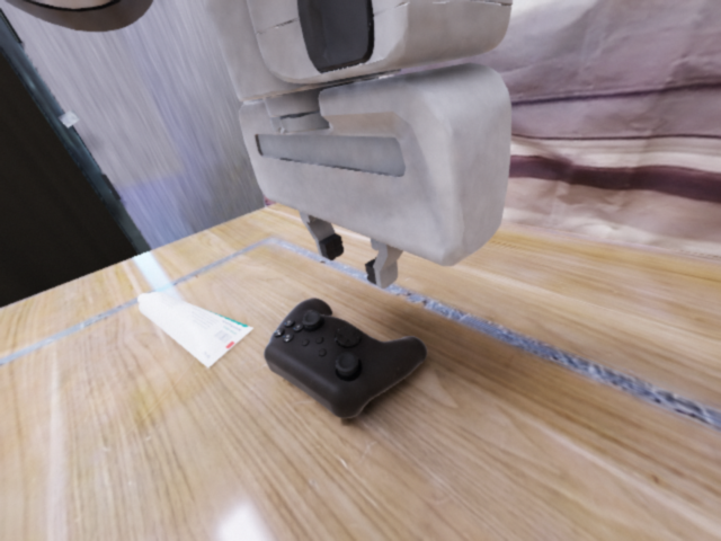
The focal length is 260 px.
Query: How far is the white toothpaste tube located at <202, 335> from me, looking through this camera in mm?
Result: It's about 318 mm away.
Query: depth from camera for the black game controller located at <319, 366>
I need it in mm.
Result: It's about 219 mm away.
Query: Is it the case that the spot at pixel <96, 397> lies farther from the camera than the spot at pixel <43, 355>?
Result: no
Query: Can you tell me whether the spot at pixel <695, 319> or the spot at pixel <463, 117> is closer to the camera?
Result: The spot at pixel <463, 117> is closer.
